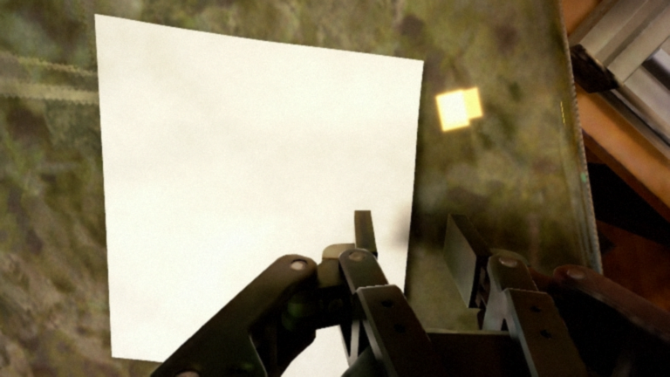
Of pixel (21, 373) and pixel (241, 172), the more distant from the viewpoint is pixel (21, 373).
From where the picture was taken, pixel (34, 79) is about 7.7 inches away.
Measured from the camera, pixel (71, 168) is 7.9 inches away.
